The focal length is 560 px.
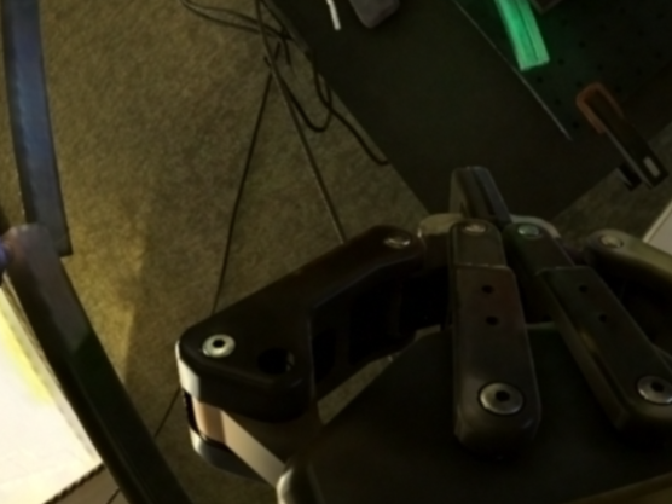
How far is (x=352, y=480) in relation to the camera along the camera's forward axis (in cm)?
6.9

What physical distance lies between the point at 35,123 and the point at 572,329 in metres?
0.293

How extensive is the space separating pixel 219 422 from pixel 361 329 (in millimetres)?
47

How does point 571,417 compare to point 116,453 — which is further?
point 116,453

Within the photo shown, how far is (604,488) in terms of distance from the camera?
0.066 m

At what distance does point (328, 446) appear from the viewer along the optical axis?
74 millimetres

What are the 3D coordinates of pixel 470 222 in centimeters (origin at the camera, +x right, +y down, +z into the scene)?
(3.0, -0.6, 12.4)

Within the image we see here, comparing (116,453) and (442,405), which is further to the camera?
(116,453)

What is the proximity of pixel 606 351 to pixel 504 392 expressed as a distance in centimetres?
2.0

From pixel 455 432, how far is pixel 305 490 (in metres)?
0.022

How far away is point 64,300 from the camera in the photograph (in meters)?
0.256

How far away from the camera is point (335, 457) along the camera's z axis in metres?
0.073

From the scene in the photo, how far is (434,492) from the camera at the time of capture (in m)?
0.067

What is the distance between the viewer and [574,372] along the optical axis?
0.281 feet

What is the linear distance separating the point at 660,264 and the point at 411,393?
0.065m

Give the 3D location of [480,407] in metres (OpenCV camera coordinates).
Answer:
(0.019, 0.021, 0.071)

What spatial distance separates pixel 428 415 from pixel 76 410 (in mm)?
229

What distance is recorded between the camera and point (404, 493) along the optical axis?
2.65 inches

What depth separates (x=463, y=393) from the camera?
0.074 metres

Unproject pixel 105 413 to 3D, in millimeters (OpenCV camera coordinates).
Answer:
(-109, 80, 249)
